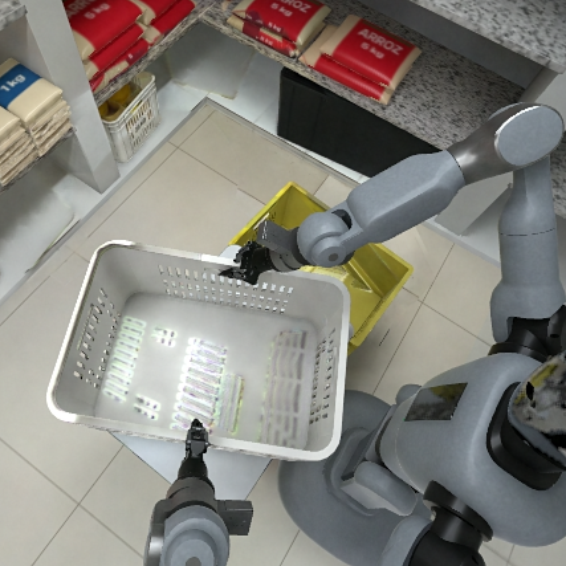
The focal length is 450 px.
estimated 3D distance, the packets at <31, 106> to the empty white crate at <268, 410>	4.3 ft
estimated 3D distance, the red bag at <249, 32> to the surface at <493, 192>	4.3 ft
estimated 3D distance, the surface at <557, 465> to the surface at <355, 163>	6.5 ft
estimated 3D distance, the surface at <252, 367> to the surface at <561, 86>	4.6 ft
